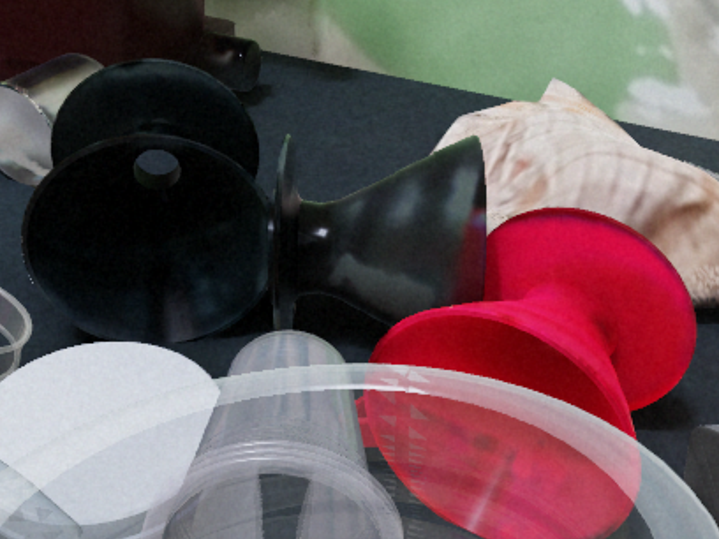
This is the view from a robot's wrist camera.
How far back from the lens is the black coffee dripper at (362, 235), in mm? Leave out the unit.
322
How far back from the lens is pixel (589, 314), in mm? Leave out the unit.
293
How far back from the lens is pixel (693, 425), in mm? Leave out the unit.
335
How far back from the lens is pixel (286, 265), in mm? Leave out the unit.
321
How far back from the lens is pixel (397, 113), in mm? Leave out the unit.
535
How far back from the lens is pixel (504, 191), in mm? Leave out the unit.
408
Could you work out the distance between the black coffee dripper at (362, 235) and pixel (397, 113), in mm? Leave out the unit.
229
